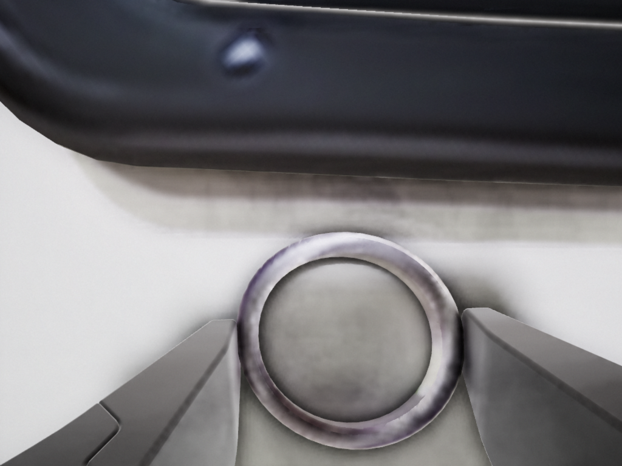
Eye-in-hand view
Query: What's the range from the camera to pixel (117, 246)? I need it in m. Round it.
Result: 0.11 m
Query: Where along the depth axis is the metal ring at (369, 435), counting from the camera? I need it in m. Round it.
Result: 0.11 m
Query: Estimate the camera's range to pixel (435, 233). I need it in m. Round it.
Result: 0.12 m
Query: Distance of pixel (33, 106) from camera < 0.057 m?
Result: nope
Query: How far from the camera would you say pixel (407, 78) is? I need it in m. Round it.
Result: 0.08 m
